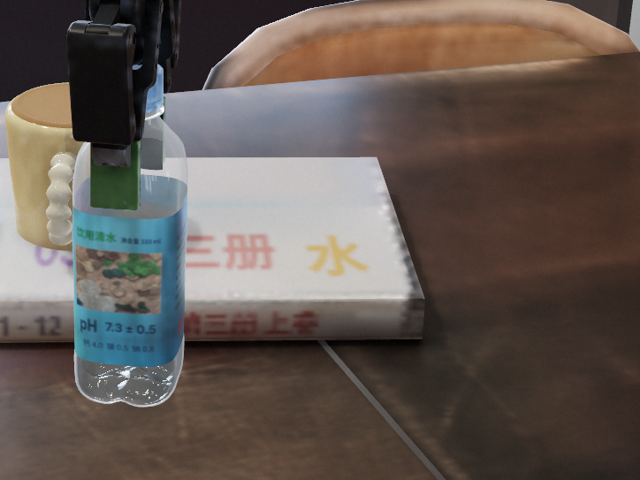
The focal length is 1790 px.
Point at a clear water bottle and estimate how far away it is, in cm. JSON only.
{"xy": [125, 284], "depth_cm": 87.5}
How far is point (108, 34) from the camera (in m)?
0.78
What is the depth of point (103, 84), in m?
0.80
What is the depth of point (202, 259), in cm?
117.9
